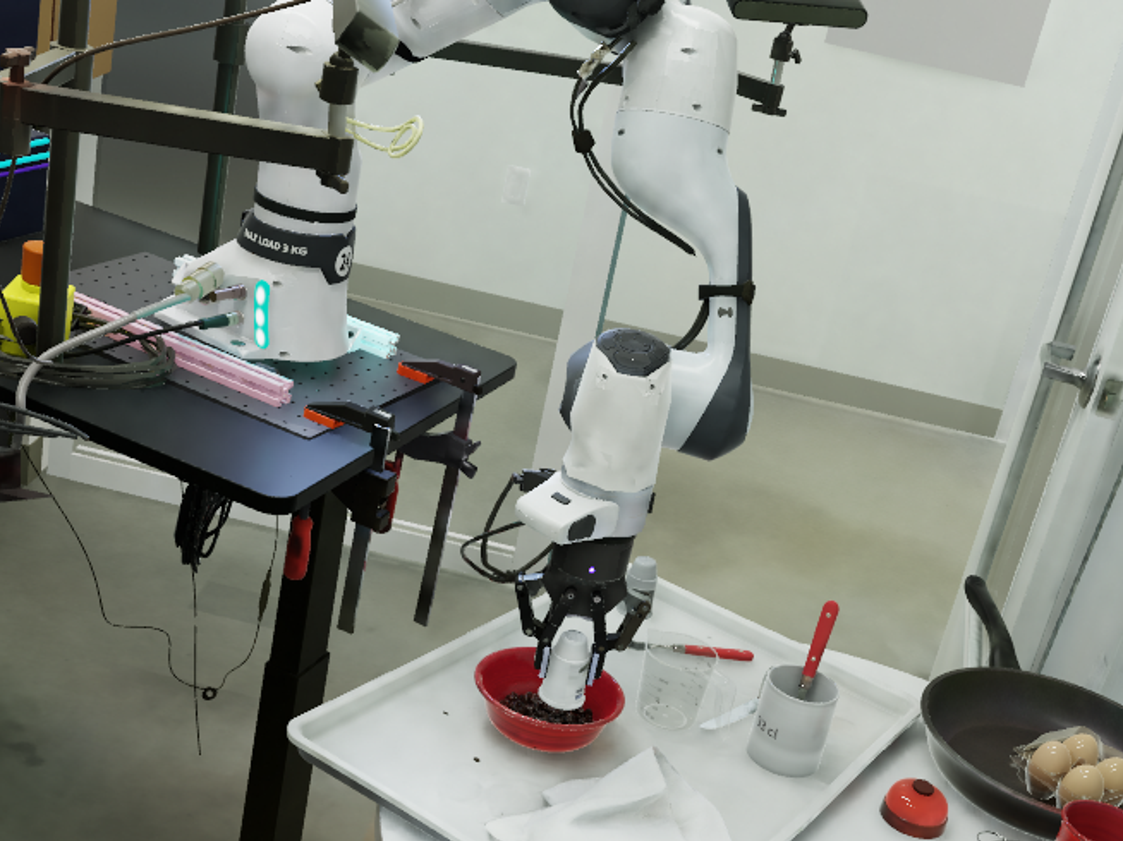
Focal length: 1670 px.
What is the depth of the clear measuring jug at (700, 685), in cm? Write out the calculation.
True size ≈ 10.5 cm
Opposite edges: (640, 676), (736, 691)
Size in pixels = √((736 - 640)² + (691 - 676)²) = 97 px
Distance = focal length · true size / size in pixels = 1670 · 10.5 / 97 = 180.8 cm
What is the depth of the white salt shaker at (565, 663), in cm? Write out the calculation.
True size ≈ 7.9 cm
Opposite edges: (560, 708), (569, 630)
Size in pixels = √((569 - 560)² + (708 - 630)²) = 79 px
Distance = focal length · true size / size in pixels = 1670 · 7.9 / 79 = 167.0 cm
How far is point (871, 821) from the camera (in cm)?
175.6
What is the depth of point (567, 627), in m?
2.008
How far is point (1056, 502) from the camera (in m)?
2.457
